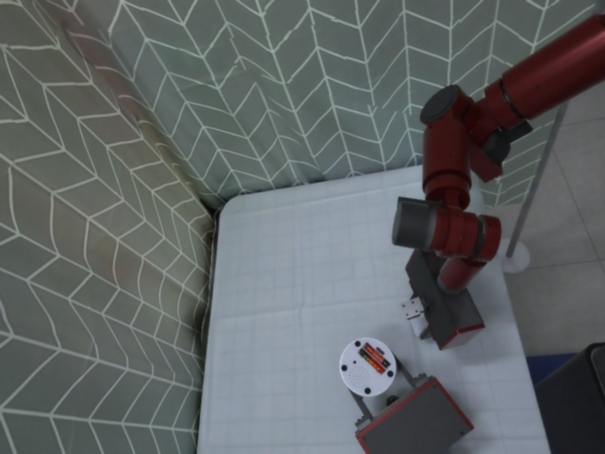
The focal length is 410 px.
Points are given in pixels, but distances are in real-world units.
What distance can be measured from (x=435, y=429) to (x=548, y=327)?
3.295ft

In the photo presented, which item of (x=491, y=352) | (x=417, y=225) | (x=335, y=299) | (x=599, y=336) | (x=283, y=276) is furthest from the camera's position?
(x=599, y=336)

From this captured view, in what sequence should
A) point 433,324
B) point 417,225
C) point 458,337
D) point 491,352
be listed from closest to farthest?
point 417,225 → point 458,337 → point 433,324 → point 491,352

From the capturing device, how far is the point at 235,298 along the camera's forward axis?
908 mm

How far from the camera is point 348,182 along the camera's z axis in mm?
971

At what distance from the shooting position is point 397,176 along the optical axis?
94.1cm

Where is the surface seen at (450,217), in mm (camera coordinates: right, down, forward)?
(175, -12, 490)

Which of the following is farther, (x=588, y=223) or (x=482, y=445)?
(x=588, y=223)

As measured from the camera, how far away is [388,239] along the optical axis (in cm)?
87.4

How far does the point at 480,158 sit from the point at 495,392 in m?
0.388

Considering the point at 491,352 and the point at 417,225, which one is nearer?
the point at 417,225

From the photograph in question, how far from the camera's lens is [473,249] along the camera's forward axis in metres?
0.497

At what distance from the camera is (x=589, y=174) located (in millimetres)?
1585

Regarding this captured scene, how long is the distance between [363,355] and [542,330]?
1026mm

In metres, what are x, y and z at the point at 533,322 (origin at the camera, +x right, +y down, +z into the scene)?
(0.779, 0.322, 1.397)

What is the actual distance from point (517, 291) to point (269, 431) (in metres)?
1.085

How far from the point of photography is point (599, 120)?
1680mm

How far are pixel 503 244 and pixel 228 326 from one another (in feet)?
3.692

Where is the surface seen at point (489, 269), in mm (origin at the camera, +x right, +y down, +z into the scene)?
(355, 81, 787)

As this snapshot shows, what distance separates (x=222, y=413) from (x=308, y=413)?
0.171m

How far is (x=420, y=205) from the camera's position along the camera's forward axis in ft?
1.661

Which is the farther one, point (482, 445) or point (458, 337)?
point (482, 445)

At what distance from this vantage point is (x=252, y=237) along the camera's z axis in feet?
3.187
